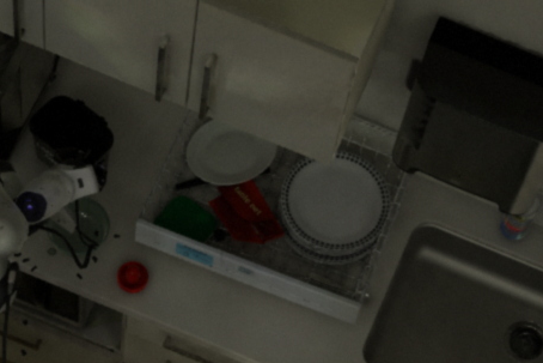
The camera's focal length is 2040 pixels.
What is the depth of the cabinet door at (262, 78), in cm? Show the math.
Real size ≈ 34.3 cm
Edge pixels: (192, 54), (345, 108)
Apparent size = √((345 − 192)² + (108 − 54)²) = 162 px
Distance from the camera = focal length × real size / apparent size = 2040 × 34.3 / 162 = 431.9 cm
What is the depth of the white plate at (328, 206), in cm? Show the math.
Real size ≈ 26.1 cm
Edge pixels: (283, 212), (388, 191)
Apparent size = √((388 − 283)² + (212 − 191)²) = 107 px
Distance from the camera = focal length × real size / apparent size = 2040 × 26.1 / 107 = 497.6 cm
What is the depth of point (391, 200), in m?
4.976
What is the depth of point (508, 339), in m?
5.021
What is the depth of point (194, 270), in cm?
485.0
